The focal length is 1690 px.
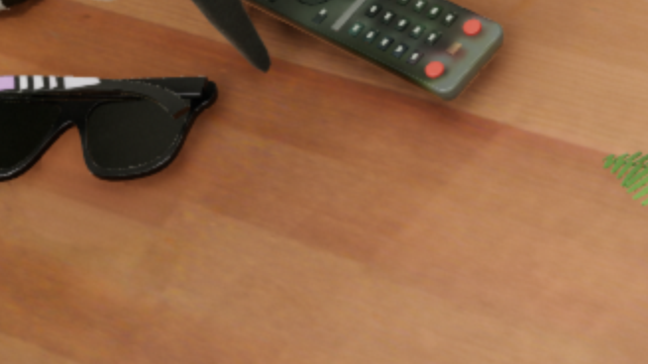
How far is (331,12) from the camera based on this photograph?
0.776 m

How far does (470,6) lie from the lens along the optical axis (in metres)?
0.775

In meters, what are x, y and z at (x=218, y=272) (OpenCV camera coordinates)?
(-0.045, 0.039, 0.731)

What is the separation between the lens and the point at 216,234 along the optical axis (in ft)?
2.438

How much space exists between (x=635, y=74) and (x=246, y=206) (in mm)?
180

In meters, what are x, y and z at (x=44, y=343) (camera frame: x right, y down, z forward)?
(-0.119, 0.069, 0.738)

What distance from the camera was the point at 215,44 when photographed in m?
0.812

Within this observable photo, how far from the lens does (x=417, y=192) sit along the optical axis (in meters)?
0.722

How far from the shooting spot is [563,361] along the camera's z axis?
0.652m

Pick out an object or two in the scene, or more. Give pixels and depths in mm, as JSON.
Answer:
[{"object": "black sunglasses", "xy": [8, 139], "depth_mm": 811}, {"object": "dark grey remote control", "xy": [397, 46], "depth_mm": 749}]

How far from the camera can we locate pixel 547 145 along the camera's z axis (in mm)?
715

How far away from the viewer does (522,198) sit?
703 mm
